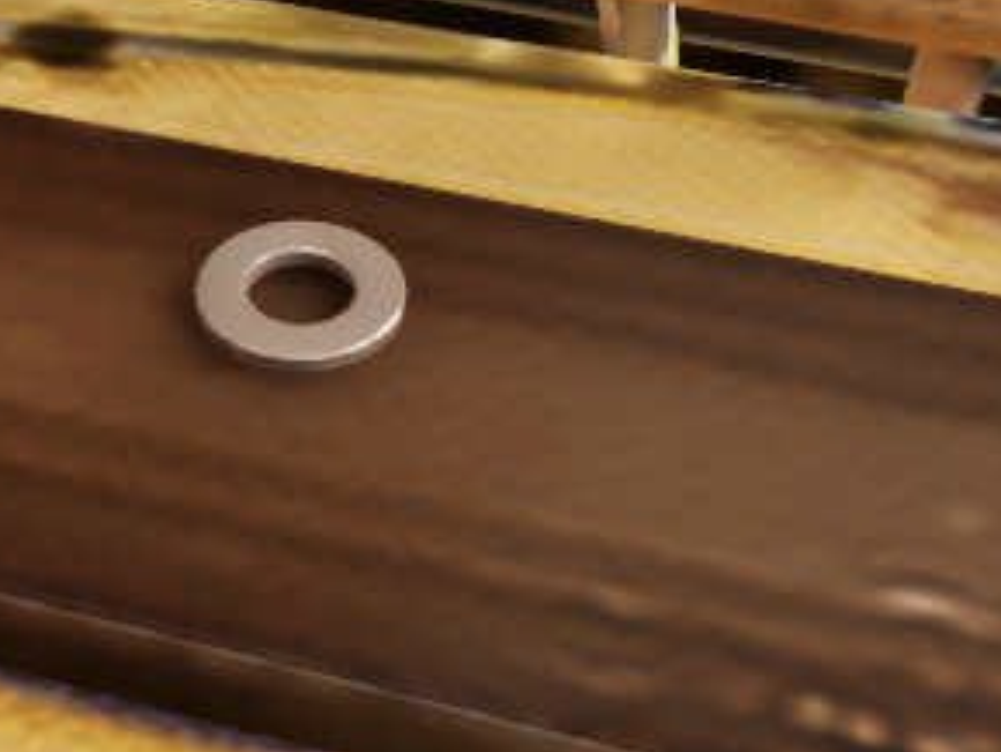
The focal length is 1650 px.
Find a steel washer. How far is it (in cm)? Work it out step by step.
Location: (337, 251)
Endpoints: (194, 296), (404, 296)
Span in the image = 404 - 194 = 210 px
Actual span ≈ 2.3 cm
Distance from the camera = focal length × actual span / span in the image = 1650 × 2.3 / 210 = 18.1 cm
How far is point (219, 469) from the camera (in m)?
0.166
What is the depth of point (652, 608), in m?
0.155
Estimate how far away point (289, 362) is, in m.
0.173
